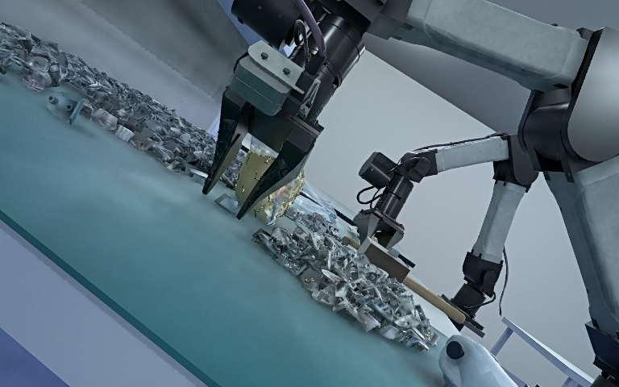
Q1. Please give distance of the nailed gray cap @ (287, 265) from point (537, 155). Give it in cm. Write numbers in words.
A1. thirty-one centimetres

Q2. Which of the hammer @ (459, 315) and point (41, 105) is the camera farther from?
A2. the hammer @ (459, 315)

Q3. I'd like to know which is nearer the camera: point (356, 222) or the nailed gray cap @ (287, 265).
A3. the nailed gray cap @ (287, 265)

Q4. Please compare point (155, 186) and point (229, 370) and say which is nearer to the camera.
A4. point (229, 370)

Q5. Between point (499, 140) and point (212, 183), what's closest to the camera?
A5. point (212, 183)

